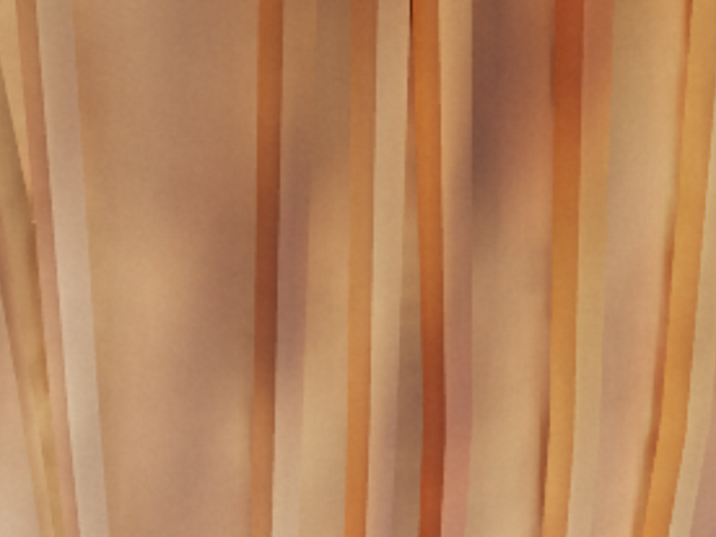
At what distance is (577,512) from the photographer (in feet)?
0.262

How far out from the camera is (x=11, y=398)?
79mm

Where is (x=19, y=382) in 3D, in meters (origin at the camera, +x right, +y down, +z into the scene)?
(-0.014, 0.005, 0.077)

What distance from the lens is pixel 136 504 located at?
0.267 ft

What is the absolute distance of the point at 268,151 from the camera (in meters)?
0.068

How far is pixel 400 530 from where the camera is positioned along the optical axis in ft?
0.270

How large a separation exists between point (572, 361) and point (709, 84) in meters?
0.012

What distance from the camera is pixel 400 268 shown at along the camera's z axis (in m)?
0.072

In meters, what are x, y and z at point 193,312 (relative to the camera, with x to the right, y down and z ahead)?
(-0.006, 0.002, 0.074)

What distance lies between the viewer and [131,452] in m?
0.079

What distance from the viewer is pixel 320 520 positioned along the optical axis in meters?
0.081

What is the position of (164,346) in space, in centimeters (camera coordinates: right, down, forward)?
(-0.8, 0.3, 7.5)

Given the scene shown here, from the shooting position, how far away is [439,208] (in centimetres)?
7.0
